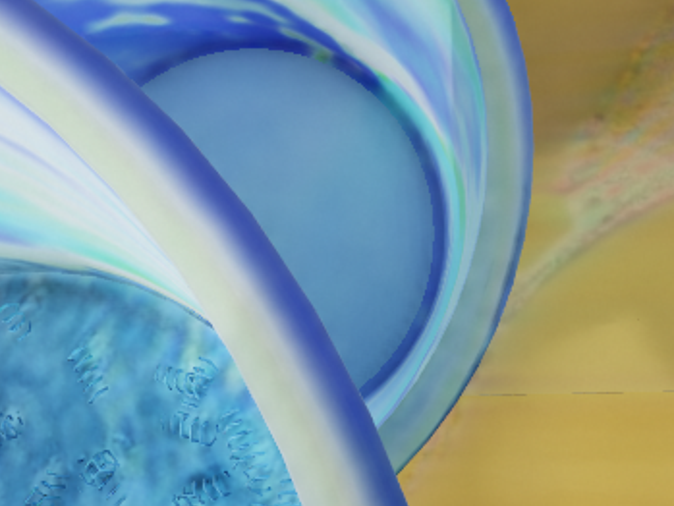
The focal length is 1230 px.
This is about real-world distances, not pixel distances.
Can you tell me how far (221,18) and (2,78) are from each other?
0.264 meters

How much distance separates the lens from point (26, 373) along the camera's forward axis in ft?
0.635

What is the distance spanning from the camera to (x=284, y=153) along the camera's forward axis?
0.357 m

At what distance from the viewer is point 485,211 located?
0.230 meters

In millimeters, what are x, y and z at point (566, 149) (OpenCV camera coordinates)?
(64, -29, 344)

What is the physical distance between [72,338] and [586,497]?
185 mm

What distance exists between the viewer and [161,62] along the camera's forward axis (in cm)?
36.6

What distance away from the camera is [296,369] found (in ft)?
0.276

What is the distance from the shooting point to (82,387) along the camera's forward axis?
191 mm

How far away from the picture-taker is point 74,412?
0.625ft

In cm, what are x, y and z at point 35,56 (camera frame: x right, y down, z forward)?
(-2.3, -1.5, 9.2)

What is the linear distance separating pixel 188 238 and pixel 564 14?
0.279 metres

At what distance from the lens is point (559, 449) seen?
0.336 m

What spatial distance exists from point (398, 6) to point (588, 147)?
0.279 ft

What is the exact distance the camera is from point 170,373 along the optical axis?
188 millimetres

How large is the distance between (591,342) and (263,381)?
0.264 m

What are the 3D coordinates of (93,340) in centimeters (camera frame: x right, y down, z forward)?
(-3.9, 1.4, 19.3)
